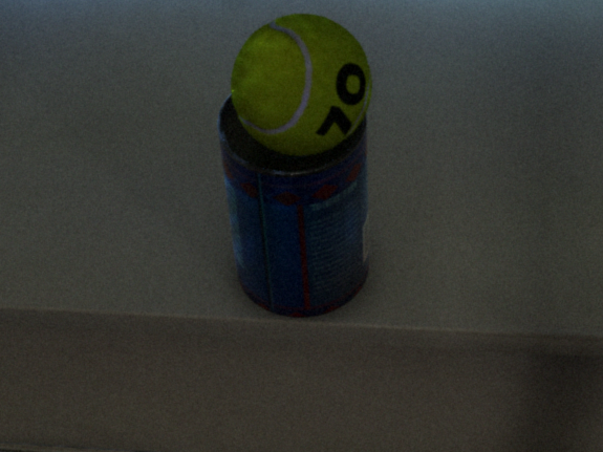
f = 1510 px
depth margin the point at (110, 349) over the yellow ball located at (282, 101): 18.7 cm
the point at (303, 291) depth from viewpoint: 79.0 cm
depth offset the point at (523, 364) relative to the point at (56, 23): -13.1 cm
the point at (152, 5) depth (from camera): 98.4 cm
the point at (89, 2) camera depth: 98.9 cm
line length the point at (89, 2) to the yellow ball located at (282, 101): 33.9 cm
